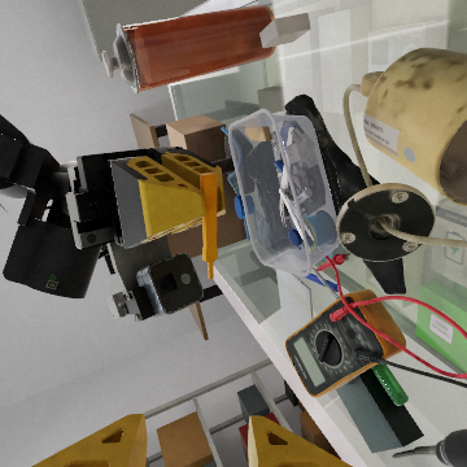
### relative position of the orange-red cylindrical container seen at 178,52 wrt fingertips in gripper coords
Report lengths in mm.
Go 27 millimetres to the left, 111 millimetres up and 322 millimetres forward.

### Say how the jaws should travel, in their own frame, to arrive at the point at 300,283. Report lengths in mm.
Measured from the fingertips in the tool frame, the point at 300,283 lies 135 millimetres to the right, 188 millimetres down and 374 millimetres forward.

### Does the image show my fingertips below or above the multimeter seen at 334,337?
In the image, the fingertips are below the multimeter seen at 334,337.

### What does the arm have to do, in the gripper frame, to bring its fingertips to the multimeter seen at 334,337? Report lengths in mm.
The TCP reaches the multimeter seen at 334,337 after a tool-frame translation of 133 millimetres to the right, 158 millimetres down and 224 millimetres forward.

